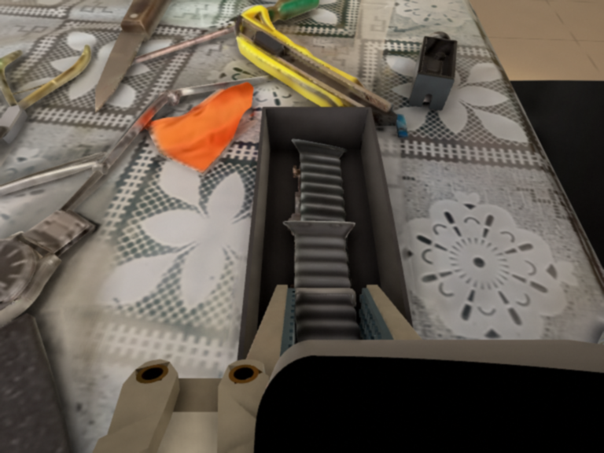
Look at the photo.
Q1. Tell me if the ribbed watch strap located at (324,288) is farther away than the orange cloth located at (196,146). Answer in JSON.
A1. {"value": false}

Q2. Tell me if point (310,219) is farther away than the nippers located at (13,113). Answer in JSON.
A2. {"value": false}

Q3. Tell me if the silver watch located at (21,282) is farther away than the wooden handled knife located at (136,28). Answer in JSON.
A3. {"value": false}

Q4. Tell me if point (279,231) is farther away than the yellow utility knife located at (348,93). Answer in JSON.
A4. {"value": false}

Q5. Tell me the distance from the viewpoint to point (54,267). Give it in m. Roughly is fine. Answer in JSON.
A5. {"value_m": 0.16}

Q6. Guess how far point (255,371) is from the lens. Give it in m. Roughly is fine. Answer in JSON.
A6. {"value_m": 0.07}

